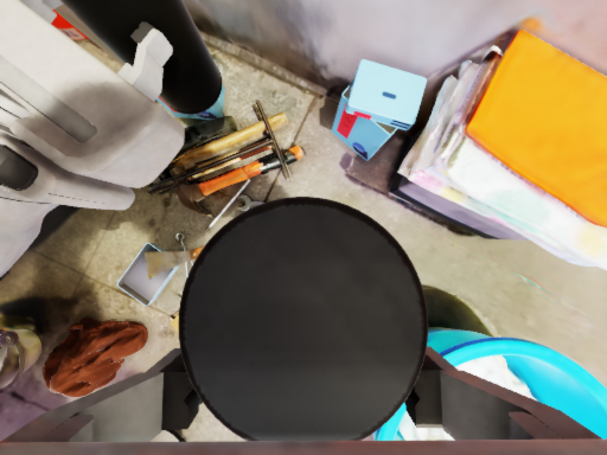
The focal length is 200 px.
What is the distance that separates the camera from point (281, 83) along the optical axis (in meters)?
0.461

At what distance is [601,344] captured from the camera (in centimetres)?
45.7

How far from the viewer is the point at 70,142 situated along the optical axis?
13.6cm

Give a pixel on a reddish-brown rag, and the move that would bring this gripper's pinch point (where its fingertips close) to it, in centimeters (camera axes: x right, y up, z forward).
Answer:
(91, 357), offset (-44.5, -21.7, 33.2)

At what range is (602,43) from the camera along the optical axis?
0.699 ft

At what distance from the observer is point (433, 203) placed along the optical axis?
398mm

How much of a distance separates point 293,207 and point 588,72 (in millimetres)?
414

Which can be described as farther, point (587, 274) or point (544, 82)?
point (587, 274)

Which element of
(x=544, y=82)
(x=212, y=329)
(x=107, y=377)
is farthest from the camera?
(x=107, y=377)

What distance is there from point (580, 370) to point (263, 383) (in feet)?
1.629

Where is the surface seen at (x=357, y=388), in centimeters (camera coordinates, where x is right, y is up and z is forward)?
(1.6, -4.9, 6.0)

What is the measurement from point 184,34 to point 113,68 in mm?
485

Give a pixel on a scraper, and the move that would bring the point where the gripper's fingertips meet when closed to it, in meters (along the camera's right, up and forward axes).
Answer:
[164,263], offset (-0.303, -0.022, 0.347)

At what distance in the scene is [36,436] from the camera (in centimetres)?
4.2

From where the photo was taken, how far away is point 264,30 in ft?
1.273

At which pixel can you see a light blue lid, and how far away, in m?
(391, 100), 0.321 m

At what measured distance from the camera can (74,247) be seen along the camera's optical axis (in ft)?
1.483

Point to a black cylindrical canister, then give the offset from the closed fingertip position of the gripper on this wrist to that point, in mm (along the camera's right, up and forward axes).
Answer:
[334, 309], offset (10, 31, -20)

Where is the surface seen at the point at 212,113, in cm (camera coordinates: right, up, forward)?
(-19.9, 25.1, 43.1)

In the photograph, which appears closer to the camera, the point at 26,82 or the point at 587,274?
the point at 26,82

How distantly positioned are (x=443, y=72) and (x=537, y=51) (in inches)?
4.26
